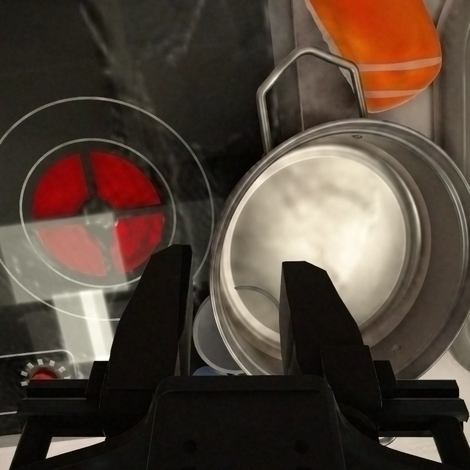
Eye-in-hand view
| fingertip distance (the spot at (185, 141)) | 2.7 inches |
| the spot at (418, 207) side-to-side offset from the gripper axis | right by 2.8 inches |
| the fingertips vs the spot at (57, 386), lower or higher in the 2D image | higher |
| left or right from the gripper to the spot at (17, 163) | left |
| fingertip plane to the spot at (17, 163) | 2.4 inches |
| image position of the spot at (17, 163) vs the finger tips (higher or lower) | higher |
